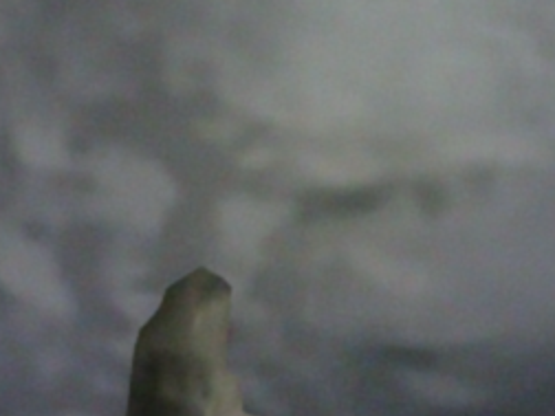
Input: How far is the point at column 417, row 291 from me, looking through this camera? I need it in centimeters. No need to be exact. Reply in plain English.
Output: From the lens, the point at column 417, row 291 is about 13 cm away.
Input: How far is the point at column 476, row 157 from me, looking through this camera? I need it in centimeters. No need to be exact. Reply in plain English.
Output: From the lens, the point at column 476, row 157 is about 12 cm away.
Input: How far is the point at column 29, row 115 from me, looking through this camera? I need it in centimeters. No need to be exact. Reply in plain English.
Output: From the lens, the point at column 29, row 115 is about 12 cm away.
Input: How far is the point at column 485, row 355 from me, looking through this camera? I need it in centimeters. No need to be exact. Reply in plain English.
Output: From the lens, the point at column 485, row 355 is about 13 cm away.
